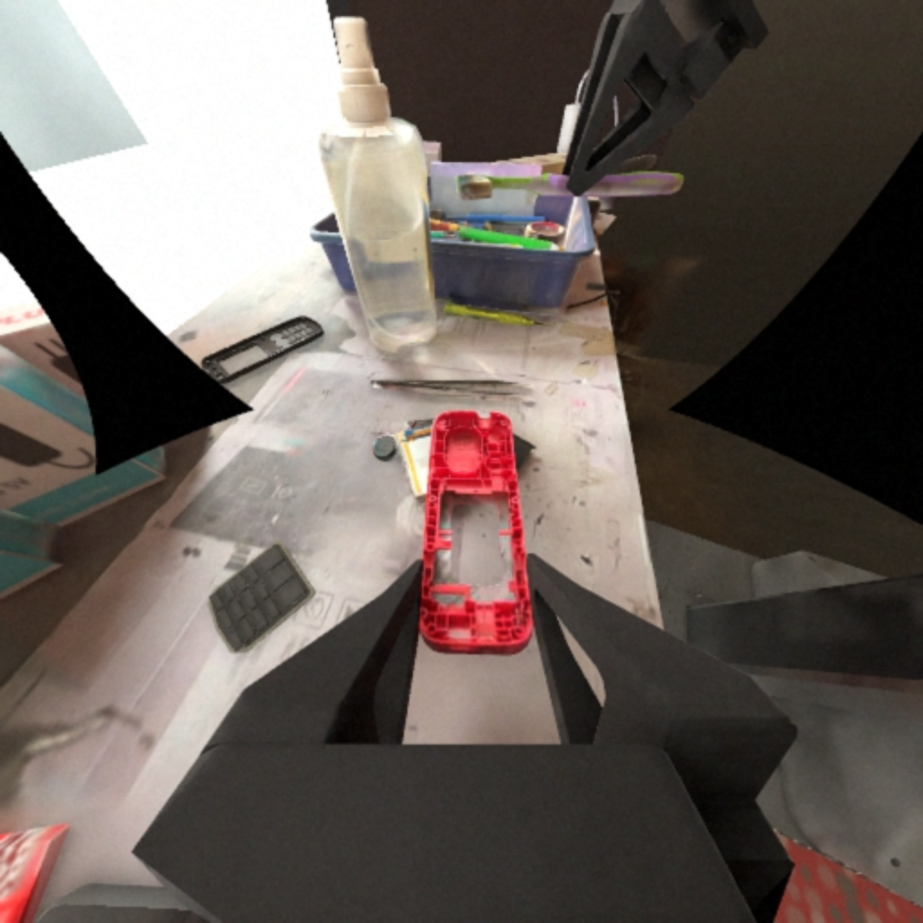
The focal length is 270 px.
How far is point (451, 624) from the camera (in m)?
0.11
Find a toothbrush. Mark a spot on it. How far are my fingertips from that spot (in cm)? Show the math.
Where the fingertips would meet: at (475, 571), depth ≈ 12.1 cm
Toothbrush: at (473, 182), depth ≈ 22.9 cm
Forward = object depth - fingertip depth = 22.9 - 12.1 = 10.8 cm
Right of the fingertips ≈ 0.4 cm
Down from the fingertips ≈ -28.0 cm
Total distance = sqrt(forward^2 + right^2 + down^2) = sqrt(10.8^2 + 0.4^2 + (-28.0)^2) = 30.0 cm
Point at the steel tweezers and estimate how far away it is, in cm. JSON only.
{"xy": [426, 386], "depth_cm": 23.6}
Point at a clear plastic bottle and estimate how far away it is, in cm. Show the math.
Pixel: (390, 256)
Edge pixels: (338, 223), (428, 208)
Apparent span = sqrt((428 - 338)^2 + (223 - 208)^2) = 91 px
Actual span ≈ 6.8 cm
Depth = focal length * actual span / apparent span = 270 * 6.8 / 91 = 20.2 cm
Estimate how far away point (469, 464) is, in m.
0.15
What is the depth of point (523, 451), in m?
0.20
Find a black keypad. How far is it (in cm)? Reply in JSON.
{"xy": [280, 586], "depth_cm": 15.3}
